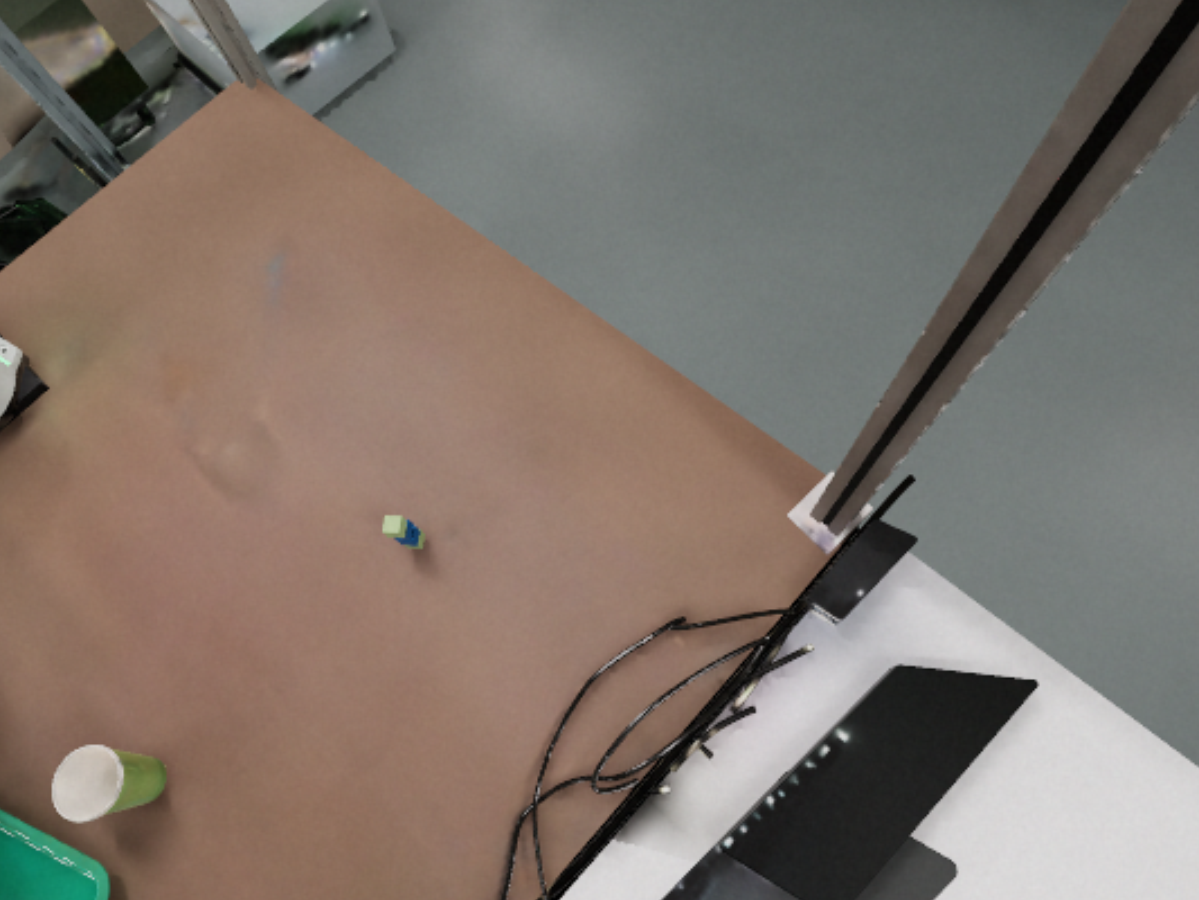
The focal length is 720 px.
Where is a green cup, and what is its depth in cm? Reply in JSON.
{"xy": [88, 768], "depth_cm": 77.3}
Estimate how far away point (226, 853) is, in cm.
78.1
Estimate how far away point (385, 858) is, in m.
0.759
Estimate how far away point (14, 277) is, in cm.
110.2
